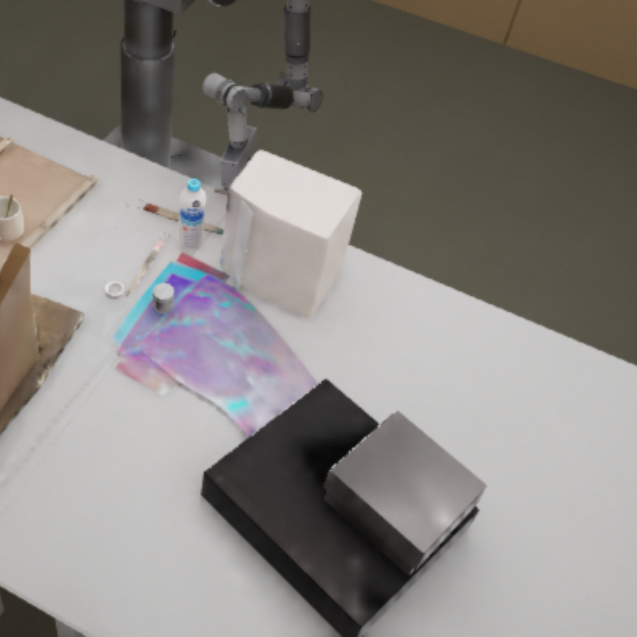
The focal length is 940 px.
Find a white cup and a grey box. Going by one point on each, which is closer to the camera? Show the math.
White cup: pixel (16, 228), depth: about 230.4 cm
Grey box: pixel (408, 513), depth: about 170.5 cm
Depths: 170.5 < 230.4
Closer: grey box
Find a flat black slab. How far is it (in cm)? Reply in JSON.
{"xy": [279, 462], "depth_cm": 188.5}
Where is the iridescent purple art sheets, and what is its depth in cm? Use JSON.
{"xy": [239, 378], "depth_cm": 211.1}
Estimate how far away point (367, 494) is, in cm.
172.4
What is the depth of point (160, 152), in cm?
291.9
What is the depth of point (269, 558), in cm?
182.8
